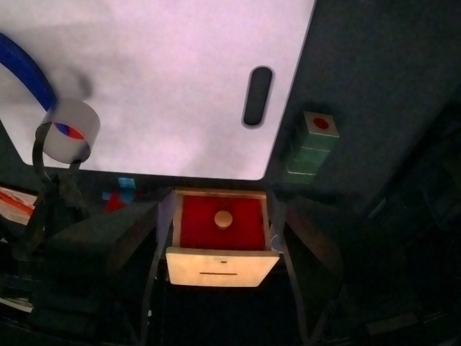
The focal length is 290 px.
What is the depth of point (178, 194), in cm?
41.7
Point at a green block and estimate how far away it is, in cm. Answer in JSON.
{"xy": [290, 160], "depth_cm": 33.3}
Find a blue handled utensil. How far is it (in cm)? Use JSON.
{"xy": [37, 85], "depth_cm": 25.7}
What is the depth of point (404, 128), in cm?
33.1
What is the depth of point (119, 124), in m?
0.32
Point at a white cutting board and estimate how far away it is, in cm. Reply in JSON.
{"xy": [159, 95], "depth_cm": 29.0}
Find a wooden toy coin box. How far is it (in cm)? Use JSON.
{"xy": [229, 241], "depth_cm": 37.5}
